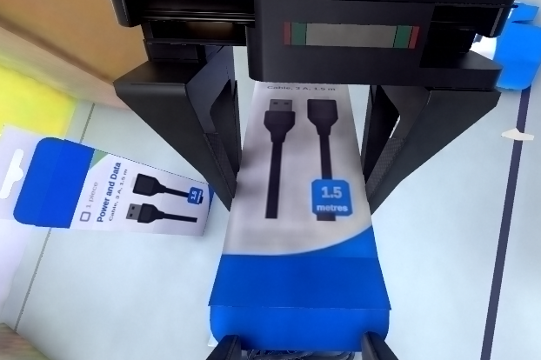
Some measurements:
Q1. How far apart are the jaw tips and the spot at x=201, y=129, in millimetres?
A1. 79 mm

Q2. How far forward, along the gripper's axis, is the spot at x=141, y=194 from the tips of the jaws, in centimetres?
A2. 17.2 cm

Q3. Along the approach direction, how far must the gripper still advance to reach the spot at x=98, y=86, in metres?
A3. 0.289 m

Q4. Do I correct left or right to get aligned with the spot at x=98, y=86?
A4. left

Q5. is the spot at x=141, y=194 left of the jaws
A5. yes

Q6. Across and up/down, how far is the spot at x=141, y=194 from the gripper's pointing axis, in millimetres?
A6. left: 144 mm; down: 20 mm

